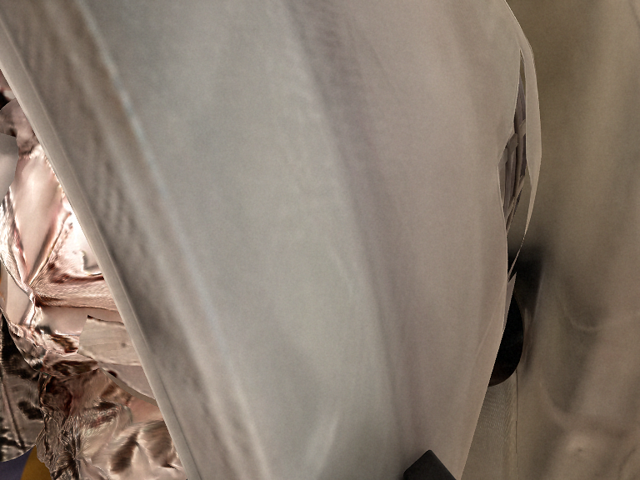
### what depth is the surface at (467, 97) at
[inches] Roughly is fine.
The depth is 5 in.

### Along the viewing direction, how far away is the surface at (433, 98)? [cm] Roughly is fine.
Its depth is about 11 cm.

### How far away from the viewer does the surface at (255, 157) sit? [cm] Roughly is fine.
6 cm or so.

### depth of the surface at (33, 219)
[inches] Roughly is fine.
Maybe 5 in.

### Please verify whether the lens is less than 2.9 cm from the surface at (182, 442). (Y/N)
N

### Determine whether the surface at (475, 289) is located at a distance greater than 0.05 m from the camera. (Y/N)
Y

